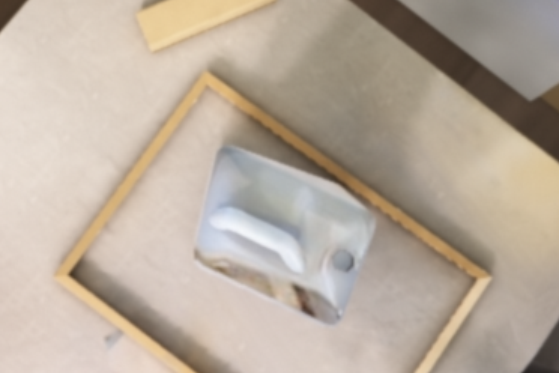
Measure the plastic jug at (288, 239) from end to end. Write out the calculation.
Physical size ≈ 17.7 cm
Edges: (201, 207), (360, 266)
Apparent size = √((360 - 201)² + (266 - 207)²) = 170 px
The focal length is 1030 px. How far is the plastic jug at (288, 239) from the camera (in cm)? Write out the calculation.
Distance = focal length × physical size / apparent size = 1030 × 17.7 / 170 = 107.2 cm
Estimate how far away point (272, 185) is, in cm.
108.4
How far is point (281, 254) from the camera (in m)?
1.055
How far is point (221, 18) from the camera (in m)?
1.308
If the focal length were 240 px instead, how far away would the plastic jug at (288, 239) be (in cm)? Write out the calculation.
Distance = focal length × physical size / apparent size = 240 × 17.7 / 170 = 25.0 cm
